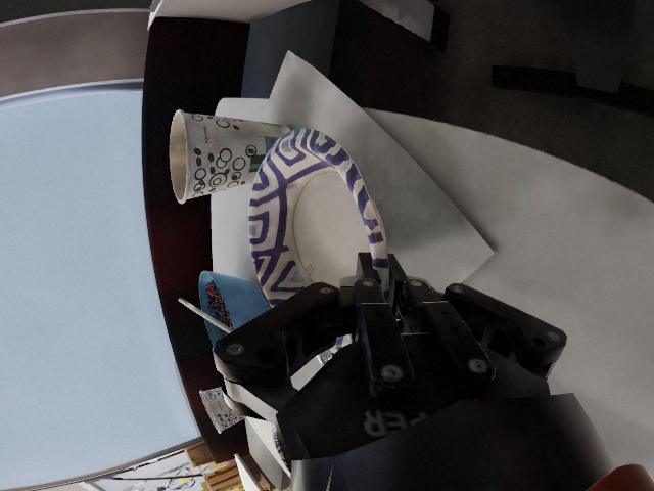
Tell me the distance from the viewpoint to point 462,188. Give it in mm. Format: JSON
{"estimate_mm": 167}

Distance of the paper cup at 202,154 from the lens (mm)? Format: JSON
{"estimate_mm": 219}

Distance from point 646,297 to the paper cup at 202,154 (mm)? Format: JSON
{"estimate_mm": 314}

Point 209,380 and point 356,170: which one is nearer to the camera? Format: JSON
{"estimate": "point 356,170"}

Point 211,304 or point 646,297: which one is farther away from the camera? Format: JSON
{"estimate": "point 211,304"}

